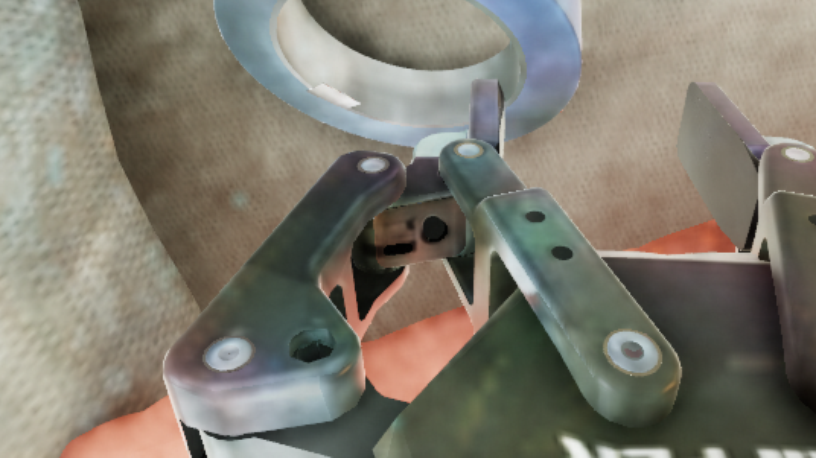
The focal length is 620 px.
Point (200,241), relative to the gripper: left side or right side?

Left, I think.

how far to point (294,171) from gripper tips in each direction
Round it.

You'd move 0.10m to the left, 0.06m down and 0.06m forward.

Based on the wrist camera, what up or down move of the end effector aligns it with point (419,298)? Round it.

Should be 0.12m down.

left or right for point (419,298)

Left, I think.

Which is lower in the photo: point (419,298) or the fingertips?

Point (419,298) is lower in the photo.

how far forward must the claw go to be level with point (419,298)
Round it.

0.05m ahead.

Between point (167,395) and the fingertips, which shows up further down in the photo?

Point (167,395) is further down in the photo.

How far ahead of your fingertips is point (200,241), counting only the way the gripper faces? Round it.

Something like 0.05m.

